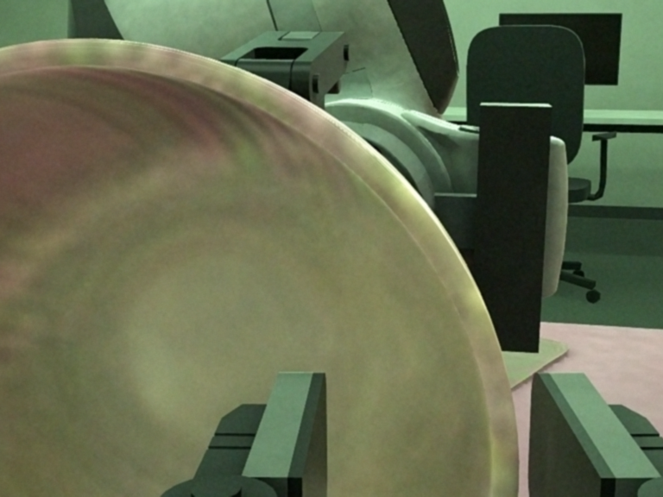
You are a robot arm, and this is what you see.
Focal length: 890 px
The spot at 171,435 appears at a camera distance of 19.2 centimeters.
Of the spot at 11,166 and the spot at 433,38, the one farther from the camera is the spot at 433,38.
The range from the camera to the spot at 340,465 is 18.2 centimeters.
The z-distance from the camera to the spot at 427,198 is 31.6 centimeters.
